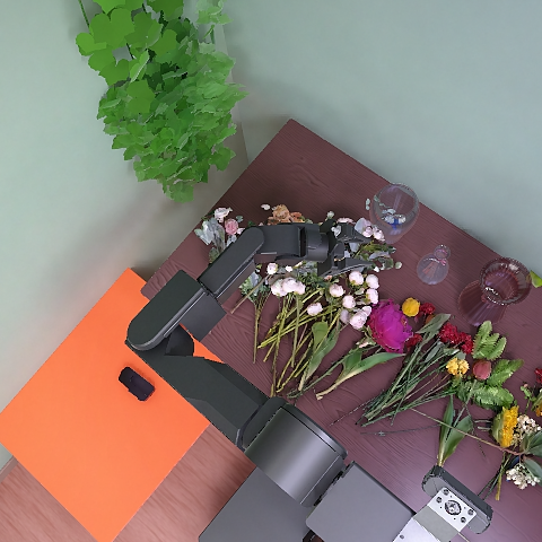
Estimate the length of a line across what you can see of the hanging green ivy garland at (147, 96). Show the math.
True span ~ 28.6 cm
Edges: (98, 110), (228, 74)
Apparent span = sqrt((228 - 98)**2 + (110 - 74)**2) = 135 px
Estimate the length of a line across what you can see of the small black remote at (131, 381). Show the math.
True span ~ 11.3 cm
Edges: (120, 372), (150, 396)
Apparent span = sqrt((150 - 120)**2 + (396 - 372)**2) = 38 px
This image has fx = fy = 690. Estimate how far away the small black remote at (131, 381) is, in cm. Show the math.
Distance from the camera = focal length * true span / apparent span = 690 * 11.3 / 38 = 205.2 cm
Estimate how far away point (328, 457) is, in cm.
100.2
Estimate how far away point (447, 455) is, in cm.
150.0
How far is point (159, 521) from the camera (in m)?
2.315
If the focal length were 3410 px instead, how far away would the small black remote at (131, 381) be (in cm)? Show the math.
Distance from the camera = focal length * true span / apparent span = 3410 * 11.3 / 38 = 1014.0 cm
